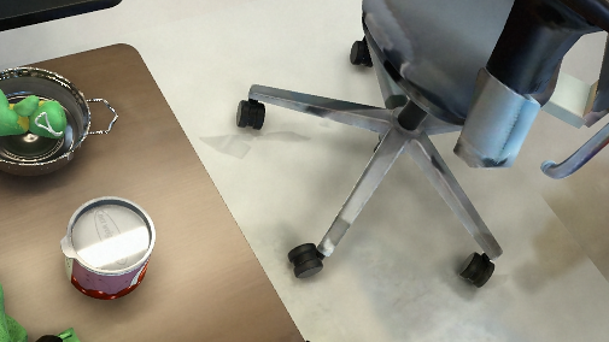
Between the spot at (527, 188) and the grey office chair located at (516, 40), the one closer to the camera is the grey office chair located at (516, 40).
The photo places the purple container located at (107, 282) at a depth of 51.5 centimeters.
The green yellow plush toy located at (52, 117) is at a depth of 56.7 centimeters.
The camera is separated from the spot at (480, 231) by 146.8 centimeters.
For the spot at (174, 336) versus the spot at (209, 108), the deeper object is the spot at (209, 108).
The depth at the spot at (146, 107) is 65.1 centimeters.
